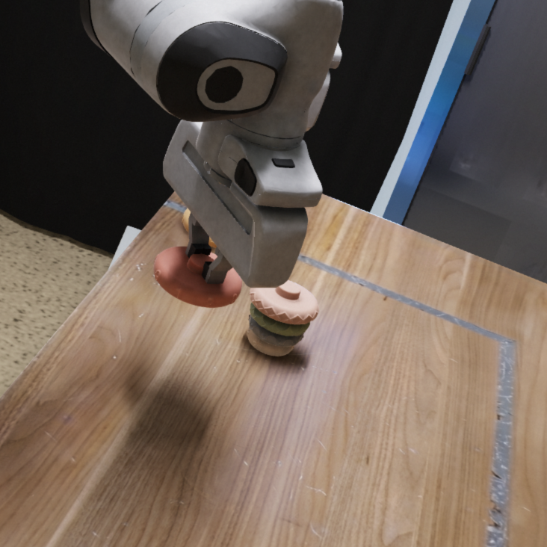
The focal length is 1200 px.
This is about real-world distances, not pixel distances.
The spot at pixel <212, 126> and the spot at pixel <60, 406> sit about 290 millimetres from each other.
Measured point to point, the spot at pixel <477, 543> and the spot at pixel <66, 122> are 2082 millimetres apart.
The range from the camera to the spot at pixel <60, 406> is 1086 millimetres.
